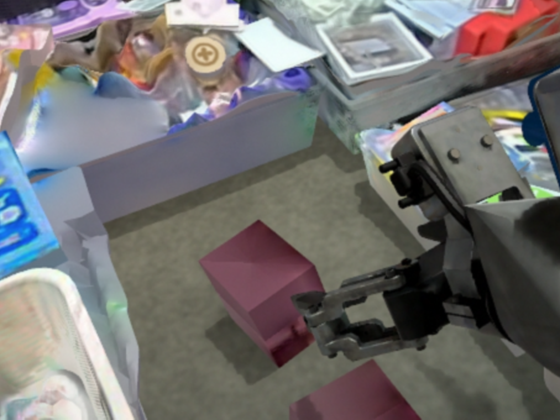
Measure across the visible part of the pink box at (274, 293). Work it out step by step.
Actual span ≈ 10.4 cm
Opposite edges: (232, 238), (312, 343)
Span in the image = √((312 - 232)² + (343 - 238)²) = 132 px
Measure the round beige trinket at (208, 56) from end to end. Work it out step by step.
Actual span ≈ 4.1 cm
Opposite edges: (185, 56), (226, 56)
Span in the image = 226 - 185 = 41 px
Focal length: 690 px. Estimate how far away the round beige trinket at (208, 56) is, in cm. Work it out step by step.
Distance = focal length · actual span / span in the image = 690 · 4.1 / 41 = 69.0 cm
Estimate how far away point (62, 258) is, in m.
0.409
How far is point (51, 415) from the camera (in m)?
0.369
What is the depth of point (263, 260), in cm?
51.1
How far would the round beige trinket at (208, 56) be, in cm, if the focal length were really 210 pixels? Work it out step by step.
Distance = focal length · actual span / span in the image = 210 · 4.1 / 41 = 21.0 cm
